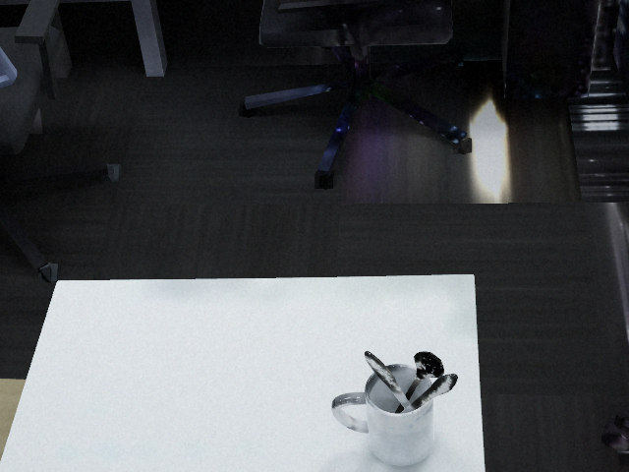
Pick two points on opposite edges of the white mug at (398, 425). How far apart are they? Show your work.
Real span ≈ 11.8 cm
Edges: (335, 398), (434, 441)
Span in pixels = √((434 - 335)² + (441 - 398)²) = 108 px
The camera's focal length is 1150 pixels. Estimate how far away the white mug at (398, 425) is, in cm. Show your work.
Depth = focal length × real span / span in pixels = 1150 × 11.8 / 108 = 125.6 cm
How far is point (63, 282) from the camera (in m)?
1.498
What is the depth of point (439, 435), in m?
1.245
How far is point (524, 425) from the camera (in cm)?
244.7
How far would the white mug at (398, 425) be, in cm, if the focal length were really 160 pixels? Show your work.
Depth = focal length × real span / span in pixels = 160 × 11.8 / 108 = 17.5 cm
